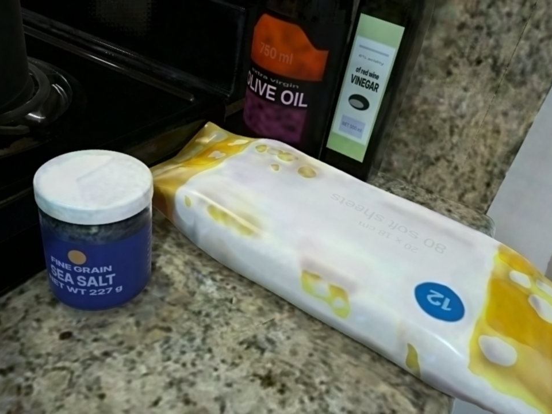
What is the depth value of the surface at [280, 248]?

316 mm

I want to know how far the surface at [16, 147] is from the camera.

346 mm

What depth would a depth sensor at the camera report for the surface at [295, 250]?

314 mm

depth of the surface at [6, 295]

312 mm

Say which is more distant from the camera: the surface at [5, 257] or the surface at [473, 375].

the surface at [5, 257]

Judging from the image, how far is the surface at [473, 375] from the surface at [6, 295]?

295 mm

